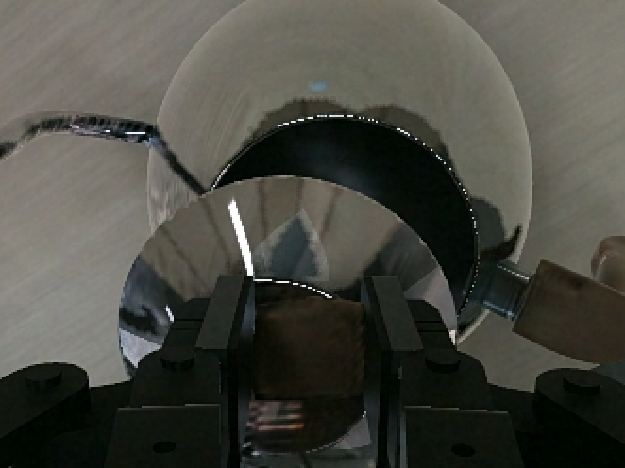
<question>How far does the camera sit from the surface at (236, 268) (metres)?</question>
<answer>0.163</answer>
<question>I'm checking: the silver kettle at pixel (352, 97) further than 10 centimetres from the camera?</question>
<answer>yes</answer>
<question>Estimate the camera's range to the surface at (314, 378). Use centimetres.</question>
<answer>14.8</answer>
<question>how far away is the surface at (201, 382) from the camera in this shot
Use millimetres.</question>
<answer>107</answer>
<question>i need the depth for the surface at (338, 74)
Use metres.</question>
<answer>0.220</answer>
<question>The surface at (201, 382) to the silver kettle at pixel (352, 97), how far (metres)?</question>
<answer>0.125</answer>
